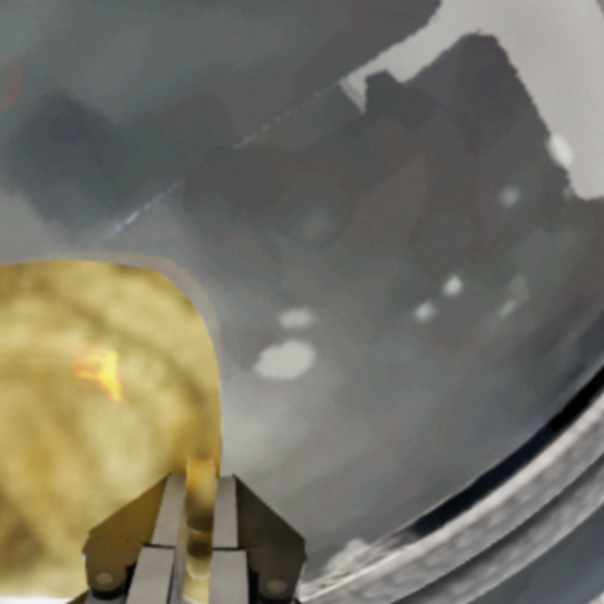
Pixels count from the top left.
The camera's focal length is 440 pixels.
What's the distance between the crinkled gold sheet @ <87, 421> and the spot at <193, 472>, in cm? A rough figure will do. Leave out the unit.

4

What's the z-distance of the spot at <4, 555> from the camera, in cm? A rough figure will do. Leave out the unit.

13

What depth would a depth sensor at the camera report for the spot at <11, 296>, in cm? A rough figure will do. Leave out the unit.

11

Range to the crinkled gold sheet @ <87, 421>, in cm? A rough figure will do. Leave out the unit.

13

